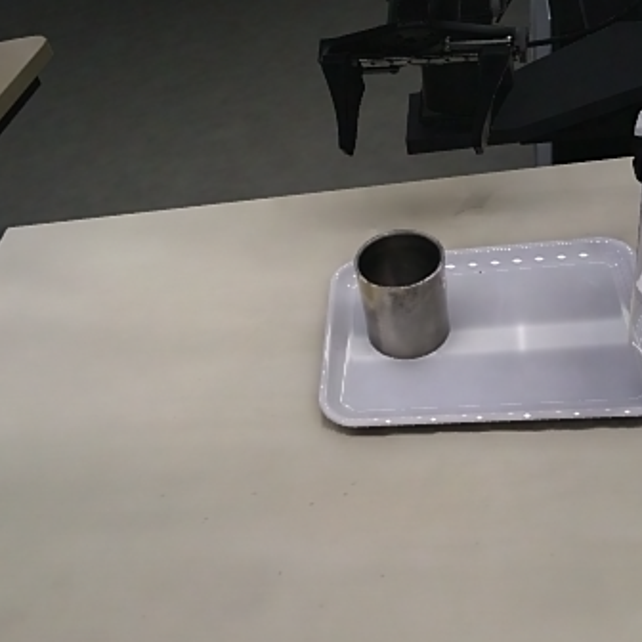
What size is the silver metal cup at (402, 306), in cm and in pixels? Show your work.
Real size ≈ 10.5 cm
Endpoints: (396, 229), (407, 359)
Size in pixels = √((407 − 396)² + (359 − 229)²) = 130 px
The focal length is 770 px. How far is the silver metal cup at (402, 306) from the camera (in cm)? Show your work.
Distance from the camera = focal length × real size / size in pixels = 770 × 10.5 / 130 = 62.2 cm
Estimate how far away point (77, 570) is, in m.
0.560
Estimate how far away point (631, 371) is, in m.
0.575
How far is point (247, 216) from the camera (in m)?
0.821
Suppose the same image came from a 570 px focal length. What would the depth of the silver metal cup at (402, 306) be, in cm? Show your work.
Distance from the camera = focal length × real size / size in pixels = 570 × 10.5 / 130 = 46.0 cm
